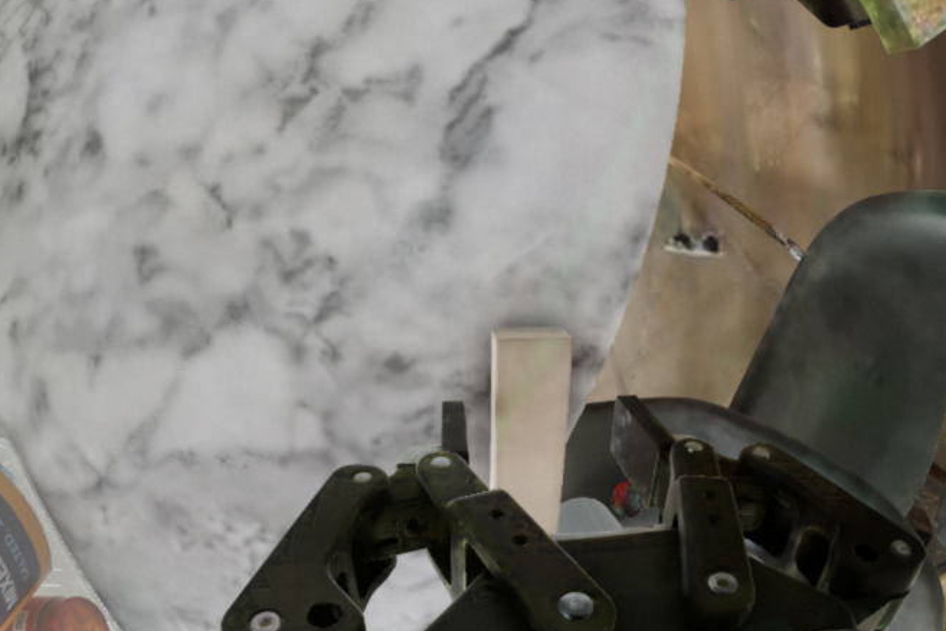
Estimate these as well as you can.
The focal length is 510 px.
How far does the hand need to go straight ahead to be even with the point at (252,61)? 16 millimetres
How far should I advance the hand so its fingertips are level with the point at (213,221)? 15 millimetres
whats the distance to the point at (297,75) from the gripper fingers 141 millimetres
If the end effector should aim straight at the point at (252,61), what in-plane move is needed? 95 millimetres to the left, 124 millimetres up
Report the point at (213,221)'s offset above or below the gripper's aim line in the end effector's frame. 69 millimetres up
